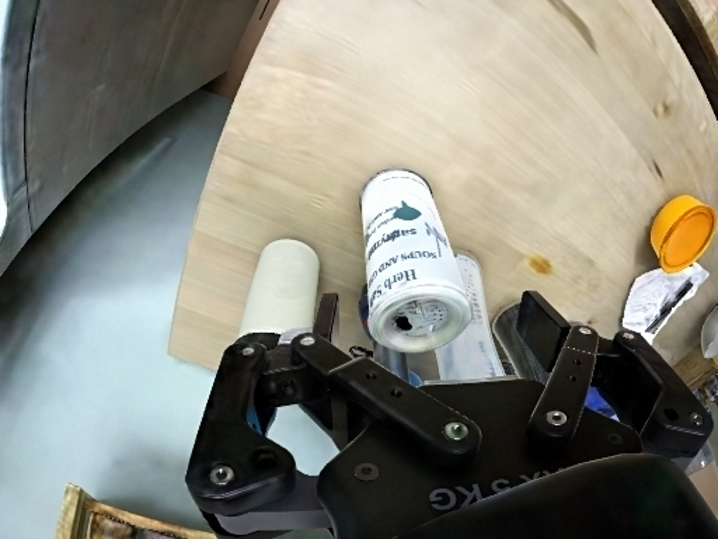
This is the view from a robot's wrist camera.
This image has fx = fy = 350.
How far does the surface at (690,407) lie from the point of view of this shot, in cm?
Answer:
6.5 cm
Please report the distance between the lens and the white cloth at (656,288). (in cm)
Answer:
31.9 cm
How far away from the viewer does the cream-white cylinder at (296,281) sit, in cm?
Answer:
23.1 cm
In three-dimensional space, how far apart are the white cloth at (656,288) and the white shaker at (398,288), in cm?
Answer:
38.2 cm
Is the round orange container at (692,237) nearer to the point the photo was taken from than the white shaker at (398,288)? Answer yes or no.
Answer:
no
